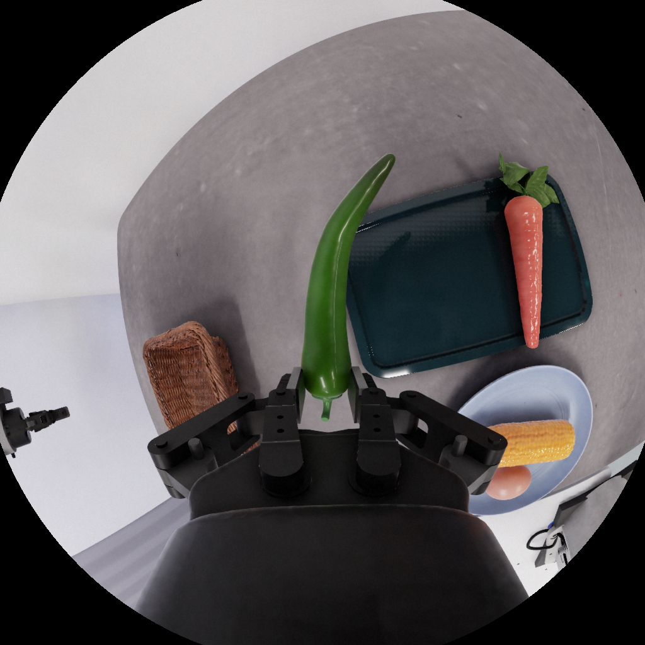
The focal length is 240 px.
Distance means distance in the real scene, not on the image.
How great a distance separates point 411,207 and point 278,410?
0.680ft

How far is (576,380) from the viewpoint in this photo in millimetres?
129

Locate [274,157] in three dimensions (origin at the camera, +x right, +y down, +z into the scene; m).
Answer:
(-0.062, -0.216, 0.254)

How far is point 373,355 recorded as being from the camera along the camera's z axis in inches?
9.21

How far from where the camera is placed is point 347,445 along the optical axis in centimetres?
7.4

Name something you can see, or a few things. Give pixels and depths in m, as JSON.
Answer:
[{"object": "brown wicker basket", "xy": [210, 351], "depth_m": 0.249}, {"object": "green chili pepper", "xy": [324, 359], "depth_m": 0.138}, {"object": "orange red carrot", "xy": [530, 227], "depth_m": 0.131}]

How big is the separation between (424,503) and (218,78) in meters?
0.56

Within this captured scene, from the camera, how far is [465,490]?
1.84 inches

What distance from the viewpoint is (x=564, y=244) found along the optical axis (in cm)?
13.8

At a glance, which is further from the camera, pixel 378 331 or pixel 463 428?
pixel 378 331

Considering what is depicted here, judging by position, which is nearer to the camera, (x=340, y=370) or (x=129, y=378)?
(x=340, y=370)

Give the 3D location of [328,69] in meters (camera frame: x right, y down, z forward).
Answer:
(0.009, -0.369, 0.203)

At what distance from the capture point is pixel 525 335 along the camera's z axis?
15.9 cm

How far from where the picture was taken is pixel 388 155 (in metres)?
0.11

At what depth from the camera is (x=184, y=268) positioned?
343 mm

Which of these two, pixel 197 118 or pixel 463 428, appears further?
pixel 197 118

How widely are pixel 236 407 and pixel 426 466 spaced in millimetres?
80

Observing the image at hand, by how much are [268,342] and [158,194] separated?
0.42 meters
